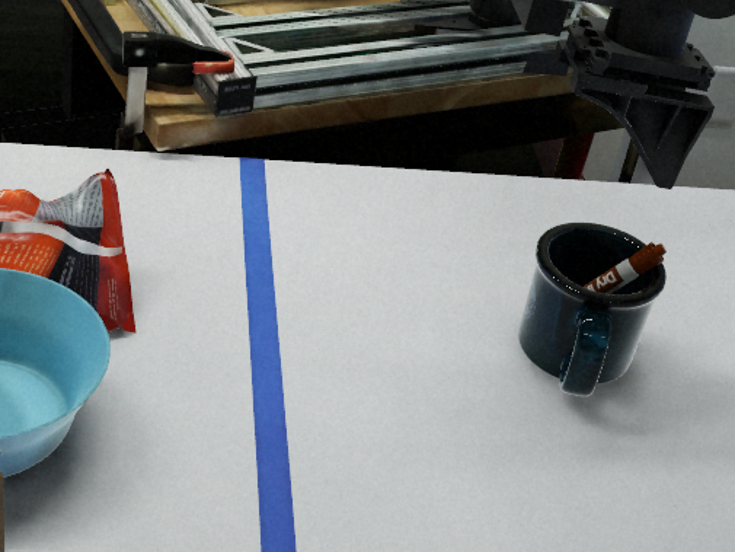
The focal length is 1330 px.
Camera distance of the point at (x=491, y=548)?
A: 0.6 meters
B: 0.9 meters
-> B
Tell me the distance from the viewpoint to the dark green mug at (x=565, y=329).
A: 1.0 meters
B: 3.1 meters
C: 1.8 meters
D: 5.5 meters
-> A
Which is farther away in this picture, the point at (x=67, y=124) or the point at (x=351, y=510)?
A: the point at (x=351, y=510)
B: the point at (x=67, y=124)
-> B
How far is the dark green mug at (x=565, y=329) from the point at (x=409, y=149)?
A: 0.8 meters
B: 0.4 meters
-> B
